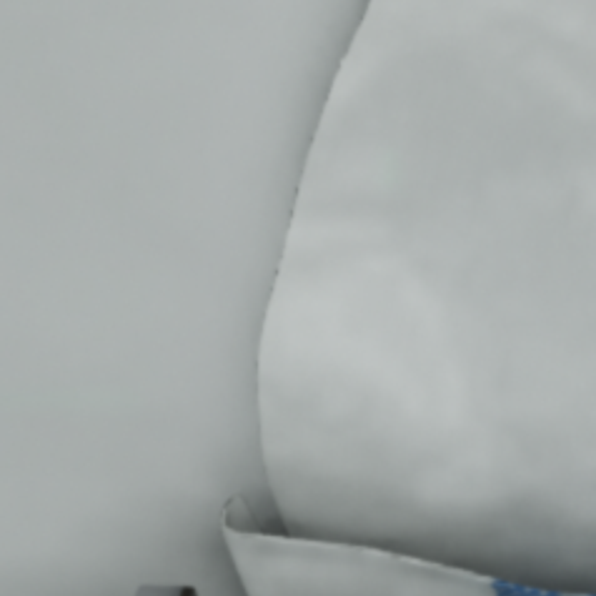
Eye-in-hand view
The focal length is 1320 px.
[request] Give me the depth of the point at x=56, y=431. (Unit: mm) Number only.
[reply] 208
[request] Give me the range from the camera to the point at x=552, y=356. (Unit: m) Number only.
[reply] 0.188
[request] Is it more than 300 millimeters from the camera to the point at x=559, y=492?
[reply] No
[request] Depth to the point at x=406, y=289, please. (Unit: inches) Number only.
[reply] 7.6
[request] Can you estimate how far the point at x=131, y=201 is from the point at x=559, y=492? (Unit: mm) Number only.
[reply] 77
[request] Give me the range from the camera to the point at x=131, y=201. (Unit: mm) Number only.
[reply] 195
